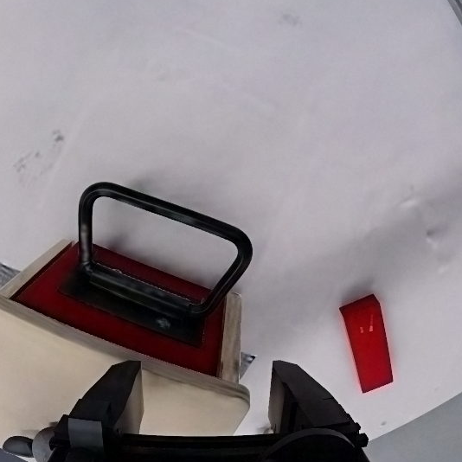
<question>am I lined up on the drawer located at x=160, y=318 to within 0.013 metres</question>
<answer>no</answer>
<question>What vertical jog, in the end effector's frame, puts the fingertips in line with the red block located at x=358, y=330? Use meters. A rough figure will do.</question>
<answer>down 0.02</answer>
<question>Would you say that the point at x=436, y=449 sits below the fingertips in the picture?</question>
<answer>yes</answer>
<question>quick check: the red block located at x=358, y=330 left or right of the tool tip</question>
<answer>right</answer>
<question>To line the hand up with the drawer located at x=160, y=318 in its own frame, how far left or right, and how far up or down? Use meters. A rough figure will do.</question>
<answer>left 0.02, up 0.01</answer>
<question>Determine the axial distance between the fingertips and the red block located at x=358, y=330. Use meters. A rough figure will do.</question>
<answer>0.09</answer>
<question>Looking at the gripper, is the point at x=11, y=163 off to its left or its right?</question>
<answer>left</answer>
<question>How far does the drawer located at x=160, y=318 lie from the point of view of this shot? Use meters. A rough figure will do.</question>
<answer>0.18</answer>
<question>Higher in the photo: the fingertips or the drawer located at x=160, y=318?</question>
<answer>the drawer located at x=160, y=318</answer>
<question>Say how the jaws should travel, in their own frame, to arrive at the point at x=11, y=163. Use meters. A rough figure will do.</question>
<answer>left 0.14, up 0.11, forward 0.10</answer>
